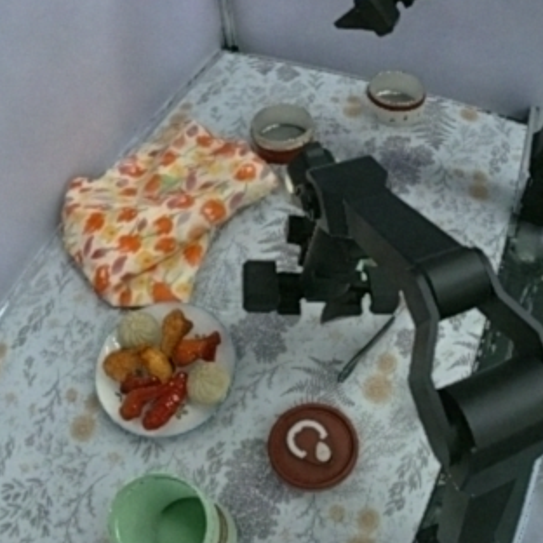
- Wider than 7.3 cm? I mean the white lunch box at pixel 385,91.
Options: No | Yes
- Yes
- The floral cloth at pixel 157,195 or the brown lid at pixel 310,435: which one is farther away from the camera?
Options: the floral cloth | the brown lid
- the floral cloth
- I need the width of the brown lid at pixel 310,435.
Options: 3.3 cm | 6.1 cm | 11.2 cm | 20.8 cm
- 11.2 cm
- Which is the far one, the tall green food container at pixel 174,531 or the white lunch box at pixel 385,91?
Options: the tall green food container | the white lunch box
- the white lunch box
